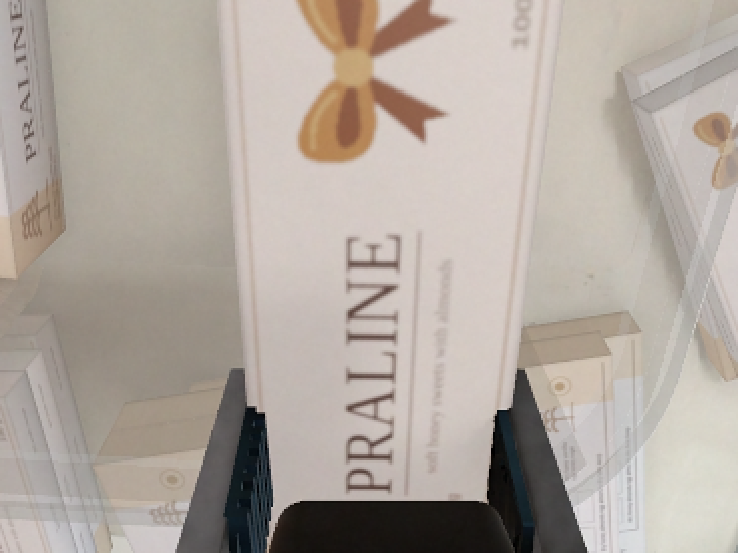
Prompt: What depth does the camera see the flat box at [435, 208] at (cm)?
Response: 12.6 cm

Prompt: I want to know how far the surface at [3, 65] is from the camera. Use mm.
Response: 261 mm

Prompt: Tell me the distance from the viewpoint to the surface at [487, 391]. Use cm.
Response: 14.1 cm

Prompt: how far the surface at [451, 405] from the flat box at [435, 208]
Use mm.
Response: 41 mm

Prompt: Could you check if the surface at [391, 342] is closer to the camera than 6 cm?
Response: No

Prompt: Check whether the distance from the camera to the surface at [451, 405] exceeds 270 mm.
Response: No

